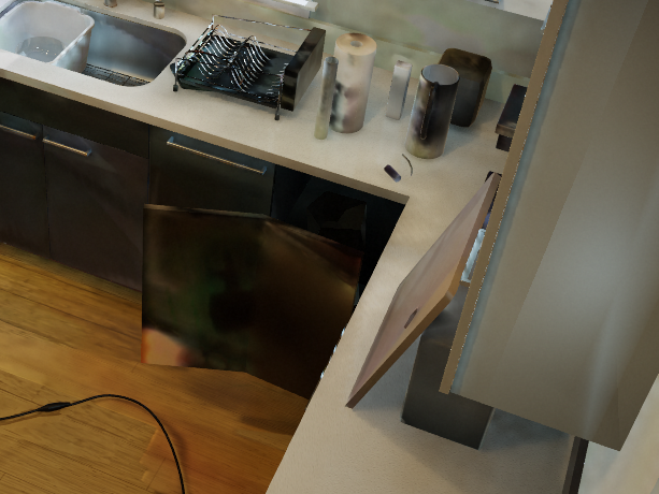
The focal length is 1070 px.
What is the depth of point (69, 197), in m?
3.765
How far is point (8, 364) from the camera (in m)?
3.729
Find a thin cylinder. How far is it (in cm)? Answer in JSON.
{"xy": [327, 81], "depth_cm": 318.6}
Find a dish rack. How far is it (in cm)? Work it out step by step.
Pixel: (216, 73)
Edges: (182, 57), (314, 76)
Span in the image = sqrt((314 - 182)^2 + (76 - 57)^2) = 133 px
True span ≈ 43.1 cm
Distance from the camera = focal length * true span / span in the image = 1070 * 43.1 / 133 = 346.7 cm
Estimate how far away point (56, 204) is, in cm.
381.5
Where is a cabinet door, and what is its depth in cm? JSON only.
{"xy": [92, 198], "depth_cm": 372.0}
